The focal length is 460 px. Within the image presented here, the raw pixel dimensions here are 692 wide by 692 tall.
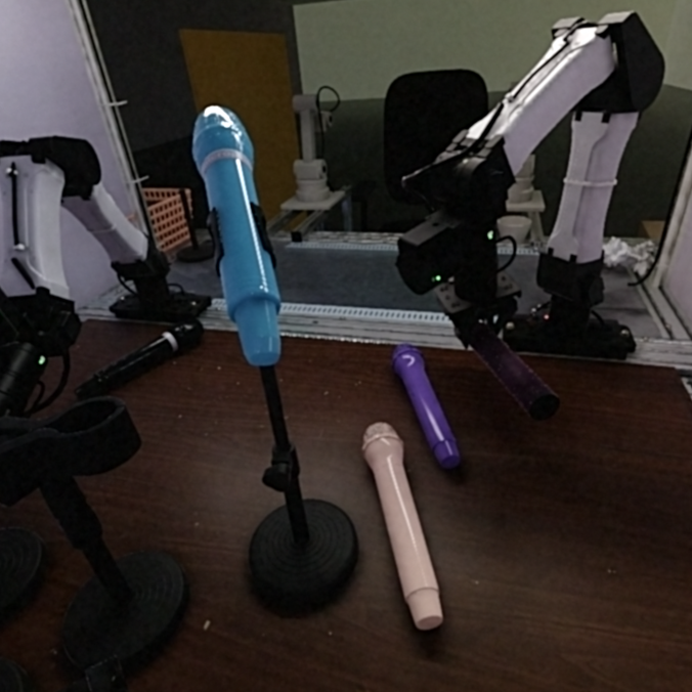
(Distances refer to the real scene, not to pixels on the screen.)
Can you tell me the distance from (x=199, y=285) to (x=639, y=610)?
101.3cm

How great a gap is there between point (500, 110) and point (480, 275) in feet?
0.608

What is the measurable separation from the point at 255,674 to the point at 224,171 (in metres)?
0.407

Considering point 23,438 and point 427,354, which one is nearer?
point 23,438

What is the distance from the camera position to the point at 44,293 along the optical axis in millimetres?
564

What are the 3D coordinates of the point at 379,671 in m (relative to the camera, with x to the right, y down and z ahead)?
(0.028, 0.271, 0.392)

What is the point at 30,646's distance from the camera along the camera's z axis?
435mm

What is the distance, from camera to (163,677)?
15.88 inches

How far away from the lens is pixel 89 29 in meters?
0.983

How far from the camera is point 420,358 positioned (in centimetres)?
70.6

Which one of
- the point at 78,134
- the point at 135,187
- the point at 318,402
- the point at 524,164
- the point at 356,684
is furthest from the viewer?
the point at 524,164

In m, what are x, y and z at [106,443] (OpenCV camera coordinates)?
(-0.170, 0.069, 0.336)

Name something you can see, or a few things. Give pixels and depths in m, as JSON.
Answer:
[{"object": "glittery purple microphone", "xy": [501, 356], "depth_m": 0.599}, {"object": "blue microphone", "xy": [259, 306], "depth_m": 0.270}, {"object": "black microphone", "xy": [118, 374], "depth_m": 0.772}, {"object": "pink microphone", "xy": [418, 598], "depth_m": 0.412}]

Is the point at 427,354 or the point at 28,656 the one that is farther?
the point at 427,354

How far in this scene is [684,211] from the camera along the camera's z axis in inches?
33.45

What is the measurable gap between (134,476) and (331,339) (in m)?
0.393

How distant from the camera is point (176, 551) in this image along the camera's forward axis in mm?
506

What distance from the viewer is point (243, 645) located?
419mm
